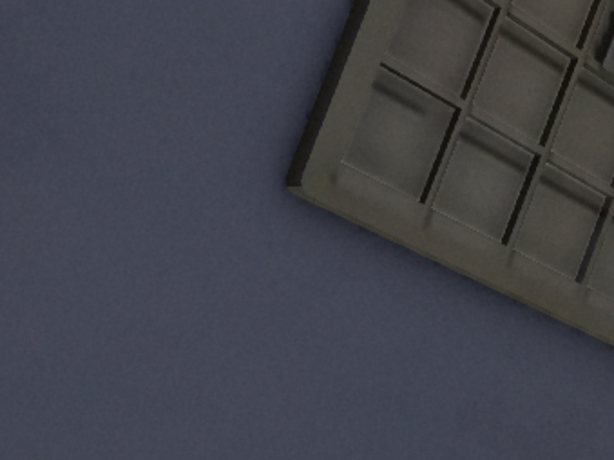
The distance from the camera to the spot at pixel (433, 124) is twenty-five centimetres.
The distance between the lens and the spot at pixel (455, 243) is twenty-five centimetres.
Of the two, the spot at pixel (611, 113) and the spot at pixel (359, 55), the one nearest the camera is the spot at pixel (359, 55).
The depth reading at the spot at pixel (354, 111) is twenty-three centimetres.
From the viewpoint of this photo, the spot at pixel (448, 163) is twenty-five centimetres away.
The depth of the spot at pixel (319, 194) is twenty-three centimetres.
